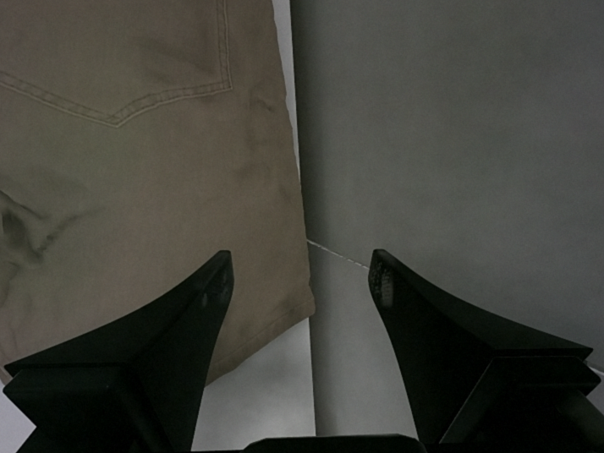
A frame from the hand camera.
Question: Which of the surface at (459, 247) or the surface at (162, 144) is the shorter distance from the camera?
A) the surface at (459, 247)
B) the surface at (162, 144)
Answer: A)

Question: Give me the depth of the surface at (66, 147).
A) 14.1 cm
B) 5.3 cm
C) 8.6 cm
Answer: A)

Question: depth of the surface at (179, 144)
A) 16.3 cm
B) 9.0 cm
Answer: A)

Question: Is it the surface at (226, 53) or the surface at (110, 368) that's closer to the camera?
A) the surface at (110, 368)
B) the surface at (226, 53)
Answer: A)

